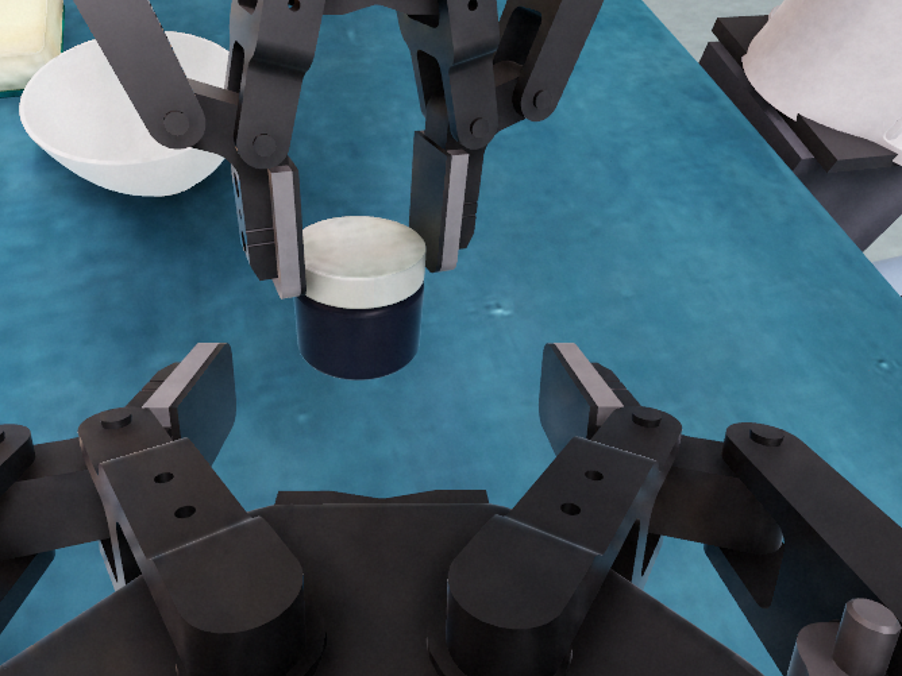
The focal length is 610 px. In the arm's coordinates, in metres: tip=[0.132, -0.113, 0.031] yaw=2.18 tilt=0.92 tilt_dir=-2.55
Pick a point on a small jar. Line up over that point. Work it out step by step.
Small jar: at (339, 356)
Where the gripper would land: (382, 515)
Offset right in the image ≈ -0.014 m
Offset up in the image ≈ 0.015 m
Image right, in the arm's axes = (cos(yaw), sin(yaw)) = (cos(2.18), sin(2.18)) = (-0.572, 0.820)
Image up, in the arm's axes = (-sin(yaw), cos(yaw)) = (-0.820, -0.572)
Move = offset right × image right + offset up × image up = -0.014 × (-0.572, 0.820) + 0.015 × (-0.820, -0.572) = (-0.004, -0.020) m
Goal = tip + move = (0.132, -0.113) + (-0.004, -0.020) = (0.128, -0.133) m
Distance to move = √((-0.004)² + (-0.020)²) = 0.02040 m
Lined up already (within 0.02 m)? 0.02040 ≥ 0.02, so no
